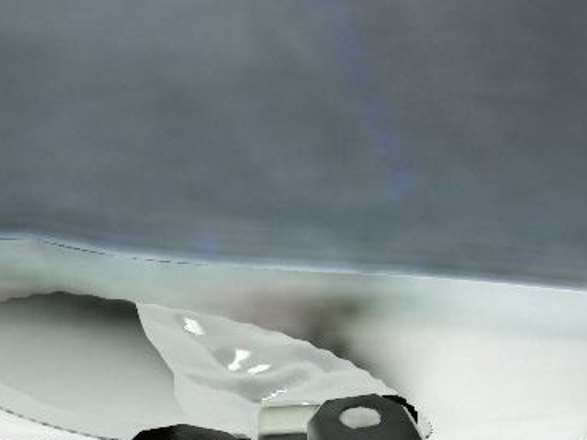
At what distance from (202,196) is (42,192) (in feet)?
0.043

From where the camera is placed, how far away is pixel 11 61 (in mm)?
97

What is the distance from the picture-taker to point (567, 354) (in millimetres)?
106

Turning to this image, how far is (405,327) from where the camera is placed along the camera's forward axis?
0.102 m

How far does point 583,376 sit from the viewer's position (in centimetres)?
11.2

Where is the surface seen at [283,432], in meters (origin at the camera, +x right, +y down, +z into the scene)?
(-0.001, 0.025, 0.131)

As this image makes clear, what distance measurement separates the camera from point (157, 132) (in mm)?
95

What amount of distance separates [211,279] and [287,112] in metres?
0.015

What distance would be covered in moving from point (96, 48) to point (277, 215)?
22 millimetres

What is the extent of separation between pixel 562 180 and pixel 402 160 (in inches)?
0.52

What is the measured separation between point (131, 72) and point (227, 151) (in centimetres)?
1.1

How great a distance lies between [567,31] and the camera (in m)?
0.100

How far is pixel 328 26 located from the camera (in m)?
0.098

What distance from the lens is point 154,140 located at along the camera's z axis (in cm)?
9.5

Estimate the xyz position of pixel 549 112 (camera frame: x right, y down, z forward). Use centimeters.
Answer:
(2.2, -0.9, 9.6)

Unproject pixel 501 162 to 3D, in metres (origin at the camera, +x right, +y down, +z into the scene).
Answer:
(0.017, -0.005, 0.094)

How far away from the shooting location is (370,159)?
9.4cm

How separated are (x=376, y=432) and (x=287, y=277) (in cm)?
3.4
